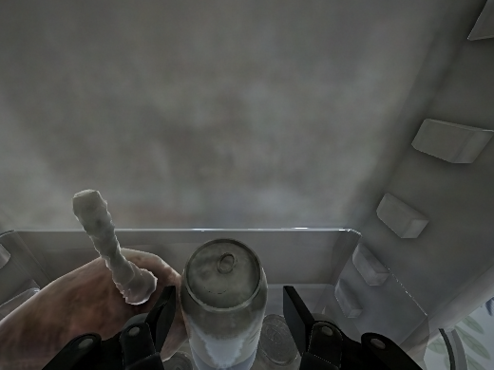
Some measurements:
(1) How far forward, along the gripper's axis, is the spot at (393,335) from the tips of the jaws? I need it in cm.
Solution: 2.0 cm
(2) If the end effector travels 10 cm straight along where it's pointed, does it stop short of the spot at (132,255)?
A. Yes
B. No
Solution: B.
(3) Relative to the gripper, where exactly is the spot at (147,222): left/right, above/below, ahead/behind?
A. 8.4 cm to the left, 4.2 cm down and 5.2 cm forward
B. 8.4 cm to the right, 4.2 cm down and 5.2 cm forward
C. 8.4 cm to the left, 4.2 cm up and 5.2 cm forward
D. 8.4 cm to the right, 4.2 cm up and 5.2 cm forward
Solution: C.
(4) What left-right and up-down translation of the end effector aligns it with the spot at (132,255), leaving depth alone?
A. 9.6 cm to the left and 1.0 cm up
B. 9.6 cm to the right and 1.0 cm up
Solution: A.
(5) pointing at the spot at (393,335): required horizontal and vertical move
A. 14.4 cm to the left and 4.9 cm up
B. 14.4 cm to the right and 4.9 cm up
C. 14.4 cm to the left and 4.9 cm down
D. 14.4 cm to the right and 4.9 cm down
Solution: D.
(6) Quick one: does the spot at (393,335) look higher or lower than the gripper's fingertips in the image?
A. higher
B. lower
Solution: B.
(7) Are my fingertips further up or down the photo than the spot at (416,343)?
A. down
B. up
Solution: B.
